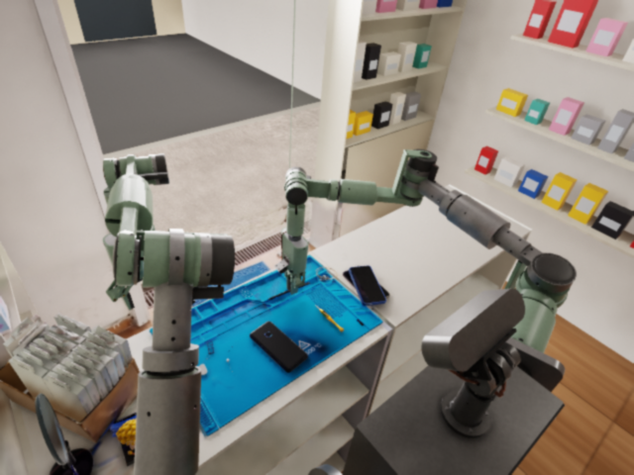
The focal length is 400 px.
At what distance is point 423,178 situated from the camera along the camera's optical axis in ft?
3.26

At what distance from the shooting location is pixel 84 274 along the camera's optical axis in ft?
6.49

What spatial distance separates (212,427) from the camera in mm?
907

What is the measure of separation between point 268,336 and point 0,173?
1.26 m

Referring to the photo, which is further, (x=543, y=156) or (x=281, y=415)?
(x=543, y=156)

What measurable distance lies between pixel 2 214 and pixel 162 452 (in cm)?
161.6

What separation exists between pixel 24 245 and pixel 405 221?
1619 millimetres

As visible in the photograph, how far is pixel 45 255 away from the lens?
1.80 metres

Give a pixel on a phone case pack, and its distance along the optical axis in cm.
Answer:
(114, 375), 85.0 cm

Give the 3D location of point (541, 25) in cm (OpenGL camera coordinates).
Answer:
(113.3, 107.3, -202.1)

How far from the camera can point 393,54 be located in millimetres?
2342

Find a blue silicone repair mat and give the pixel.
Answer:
(233, 322)

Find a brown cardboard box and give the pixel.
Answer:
(105,419)

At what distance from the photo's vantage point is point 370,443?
52.4cm

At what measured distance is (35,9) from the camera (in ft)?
4.39

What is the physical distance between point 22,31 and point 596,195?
261.9 cm

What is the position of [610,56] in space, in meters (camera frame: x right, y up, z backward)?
(1.371, 0.844, -1.867)

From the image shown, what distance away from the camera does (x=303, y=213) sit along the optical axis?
102.3 cm

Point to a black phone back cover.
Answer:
[286, 356]

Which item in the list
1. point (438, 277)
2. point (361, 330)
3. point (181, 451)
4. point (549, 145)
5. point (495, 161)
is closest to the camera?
point (181, 451)

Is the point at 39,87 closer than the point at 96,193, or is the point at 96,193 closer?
the point at 39,87
